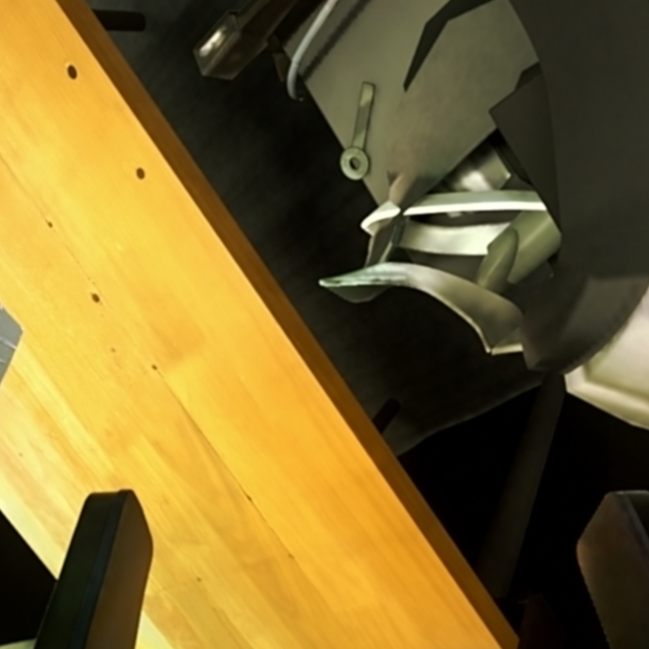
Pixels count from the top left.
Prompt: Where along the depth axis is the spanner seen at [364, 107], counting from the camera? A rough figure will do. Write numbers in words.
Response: fourteen inches

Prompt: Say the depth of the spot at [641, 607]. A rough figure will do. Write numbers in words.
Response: four inches

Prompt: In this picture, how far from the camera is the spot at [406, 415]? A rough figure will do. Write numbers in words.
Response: fifty-seven inches

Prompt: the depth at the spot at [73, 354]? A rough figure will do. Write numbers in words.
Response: twenty-two inches

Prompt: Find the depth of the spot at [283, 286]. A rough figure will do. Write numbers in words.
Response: fifty-eight inches

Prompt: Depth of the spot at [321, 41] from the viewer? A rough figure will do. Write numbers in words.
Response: fourteen inches

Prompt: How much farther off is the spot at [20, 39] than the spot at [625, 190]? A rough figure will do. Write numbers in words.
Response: eleven inches

